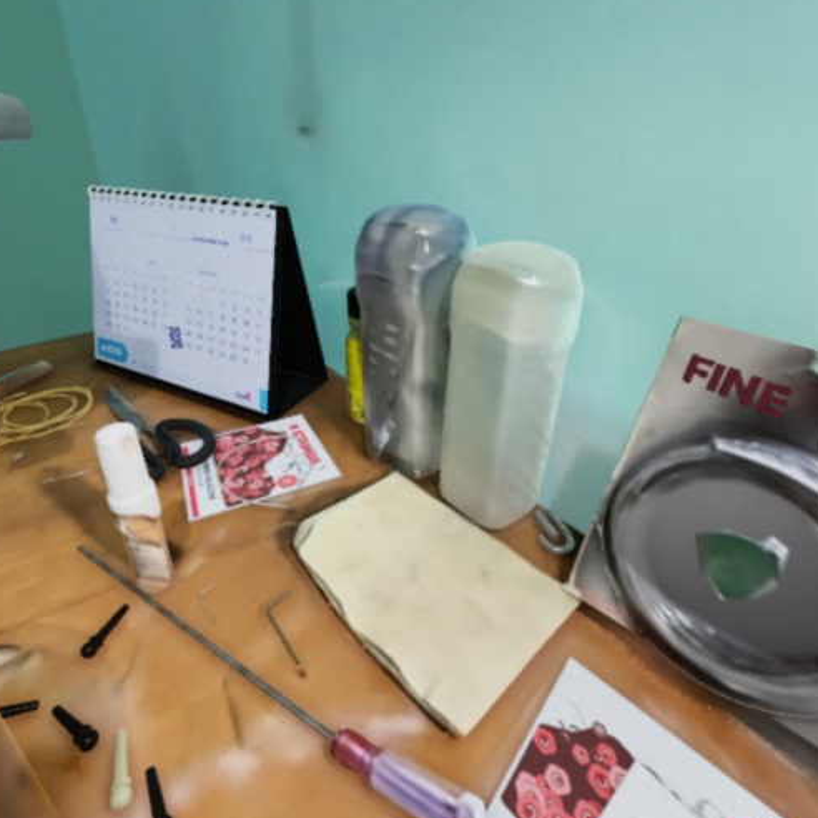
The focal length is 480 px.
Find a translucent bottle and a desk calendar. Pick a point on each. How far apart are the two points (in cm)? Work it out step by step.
Translucent bottle: pixel (491, 308), depth ≈ 24.7 cm
Desk calendar: pixel (193, 330), depth ≈ 44.6 cm
Difference in the image plane ≈ 23.0 cm
Depth difference = 44.6 - 24.7 = 19.9 cm
Total distance = √(difference in the image plane² + depth difference²) = √(23.0² + 19.9²) = 30.4 cm
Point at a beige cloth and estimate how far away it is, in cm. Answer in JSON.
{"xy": [434, 629], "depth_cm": 23.6}
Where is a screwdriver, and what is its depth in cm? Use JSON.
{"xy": [451, 803], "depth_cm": 17.0}
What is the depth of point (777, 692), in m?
0.183
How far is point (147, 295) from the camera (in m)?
0.469
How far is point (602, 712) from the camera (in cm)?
20.8
